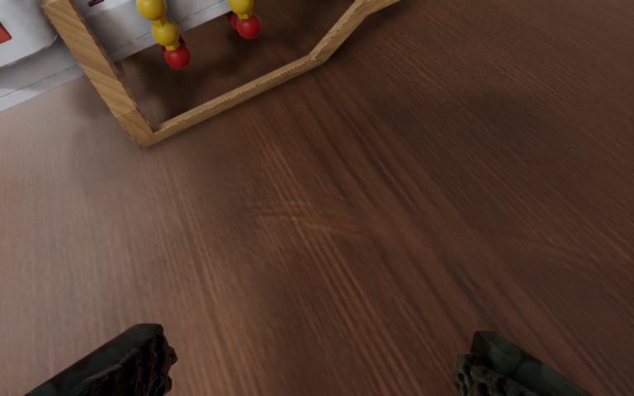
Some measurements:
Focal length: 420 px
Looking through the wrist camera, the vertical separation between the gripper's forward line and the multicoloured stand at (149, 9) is seven centimetres up.
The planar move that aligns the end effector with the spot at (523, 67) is ten centimetres right and four centimetres up.
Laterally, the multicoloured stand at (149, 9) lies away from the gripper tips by seven centimetres left.
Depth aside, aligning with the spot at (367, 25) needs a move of three centimetres right and six centimetres up.
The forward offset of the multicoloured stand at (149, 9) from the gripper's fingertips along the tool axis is fourteen centimetres.
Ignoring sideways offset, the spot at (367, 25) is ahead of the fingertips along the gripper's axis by twenty centimetres.
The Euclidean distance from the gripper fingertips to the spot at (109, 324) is eleven centimetres.
